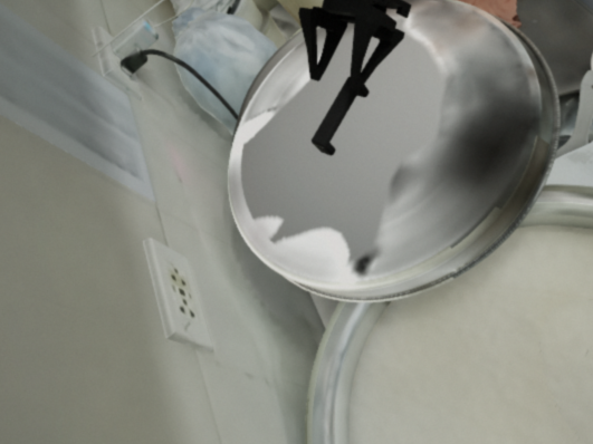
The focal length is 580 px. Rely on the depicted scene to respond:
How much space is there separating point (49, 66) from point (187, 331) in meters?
0.364

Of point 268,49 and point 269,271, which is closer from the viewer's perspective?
point 269,271

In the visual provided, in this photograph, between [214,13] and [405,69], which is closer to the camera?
[405,69]

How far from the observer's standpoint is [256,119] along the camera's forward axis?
76.9 centimetres

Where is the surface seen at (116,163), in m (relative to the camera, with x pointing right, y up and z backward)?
(-0.212, 0.069, -0.681)

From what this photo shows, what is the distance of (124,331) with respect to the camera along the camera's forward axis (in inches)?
20.10

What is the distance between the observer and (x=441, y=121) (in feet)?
2.025

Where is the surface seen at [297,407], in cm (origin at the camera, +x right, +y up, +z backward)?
(0.1, -21.9, -70.5)

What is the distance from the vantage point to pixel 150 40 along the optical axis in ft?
2.811

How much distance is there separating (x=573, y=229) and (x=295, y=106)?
0.348 m

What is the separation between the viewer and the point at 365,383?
2.152 feet

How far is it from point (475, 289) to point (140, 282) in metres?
0.349

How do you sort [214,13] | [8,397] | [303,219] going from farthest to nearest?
[214,13] → [303,219] → [8,397]

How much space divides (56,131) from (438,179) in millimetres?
402

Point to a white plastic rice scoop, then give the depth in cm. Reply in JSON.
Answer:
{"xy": [582, 127], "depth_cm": 76.0}

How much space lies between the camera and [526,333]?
22.97 inches

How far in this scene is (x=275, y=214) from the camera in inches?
27.08

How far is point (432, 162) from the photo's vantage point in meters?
0.605
